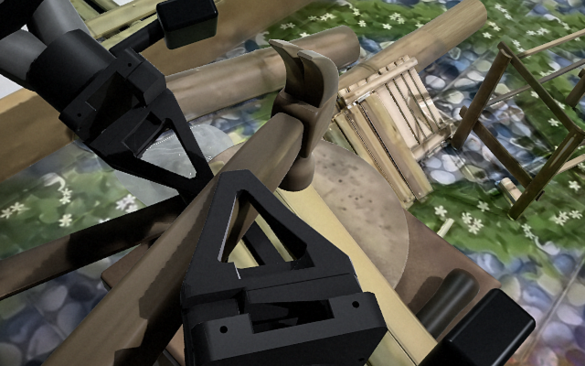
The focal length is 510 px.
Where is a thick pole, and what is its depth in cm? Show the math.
Position in the image: (427, 36)
Endpoints: (404, 35), (423, 69)
Apparent span = √((423 - 404)² + (69 - 35)²) = 39 px
True span ≈ 8.2 cm
Distance = focal length · true span / apparent span = 510 · 8.2 / 39 = 107.2 cm
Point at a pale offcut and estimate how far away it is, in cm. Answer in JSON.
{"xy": [513, 192], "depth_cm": 94.4}
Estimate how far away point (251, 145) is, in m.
0.263
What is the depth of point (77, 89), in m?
0.344
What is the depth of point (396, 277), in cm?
37.4
